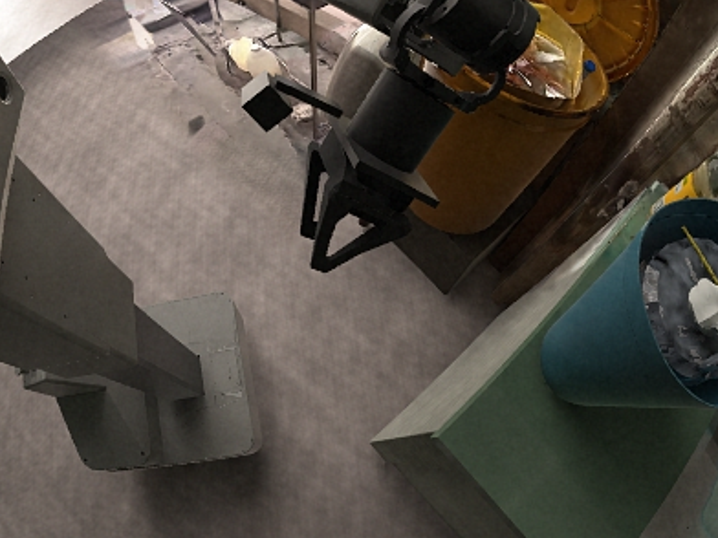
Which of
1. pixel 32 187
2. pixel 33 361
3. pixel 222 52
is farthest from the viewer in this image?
pixel 222 52

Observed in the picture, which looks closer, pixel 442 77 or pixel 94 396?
pixel 442 77

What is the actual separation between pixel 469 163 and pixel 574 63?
0.372 meters

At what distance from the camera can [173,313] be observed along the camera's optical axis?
126.7 centimetres

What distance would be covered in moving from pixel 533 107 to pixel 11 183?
0.848 metres

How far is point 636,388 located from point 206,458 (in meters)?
1.101

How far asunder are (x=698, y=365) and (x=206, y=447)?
1169 millimetres

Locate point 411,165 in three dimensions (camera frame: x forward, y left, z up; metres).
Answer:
(0.299, -0.036, 0.071)

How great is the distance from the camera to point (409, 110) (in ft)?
0.892

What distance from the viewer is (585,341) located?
1.463 feet

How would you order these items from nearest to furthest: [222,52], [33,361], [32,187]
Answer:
1. [32,187]
2. [33,361]
3. [222,52]

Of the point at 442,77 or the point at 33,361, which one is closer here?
the point at 33,361

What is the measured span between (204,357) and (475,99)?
1142mm

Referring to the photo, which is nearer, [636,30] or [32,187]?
[32,187]

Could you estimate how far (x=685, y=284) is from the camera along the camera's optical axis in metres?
0.375

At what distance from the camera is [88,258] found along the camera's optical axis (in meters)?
0.552

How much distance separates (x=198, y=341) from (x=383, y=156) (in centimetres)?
111.0

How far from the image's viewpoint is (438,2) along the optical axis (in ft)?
0.780

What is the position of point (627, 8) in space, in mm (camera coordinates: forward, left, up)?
(818, -657, 642)

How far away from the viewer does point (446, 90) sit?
0.863 feet

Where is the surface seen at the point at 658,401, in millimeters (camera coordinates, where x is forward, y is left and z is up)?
(366, -308, -121)

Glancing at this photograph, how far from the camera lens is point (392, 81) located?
0.888 feet

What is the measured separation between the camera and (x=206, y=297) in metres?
1.297
